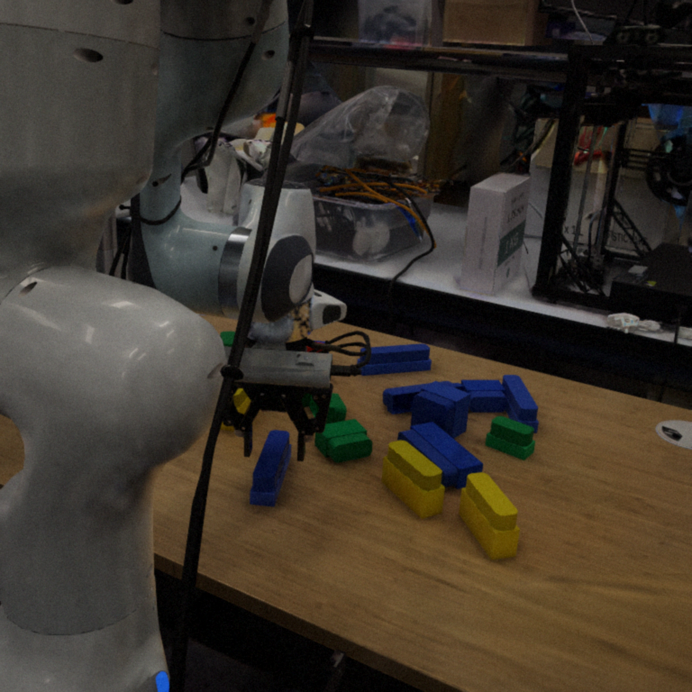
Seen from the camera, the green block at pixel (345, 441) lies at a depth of 110.6 centimetres.
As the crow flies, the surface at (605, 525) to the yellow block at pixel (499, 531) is 17.3 centimetres.
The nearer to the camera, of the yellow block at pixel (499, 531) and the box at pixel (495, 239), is the yellow block.
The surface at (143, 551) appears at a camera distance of 57.9 centimetres.
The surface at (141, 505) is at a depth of 55.2 centimetres.
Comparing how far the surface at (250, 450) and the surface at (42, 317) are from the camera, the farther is the surface at (250, 450).
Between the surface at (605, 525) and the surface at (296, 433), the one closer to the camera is the surface at (605, 525).
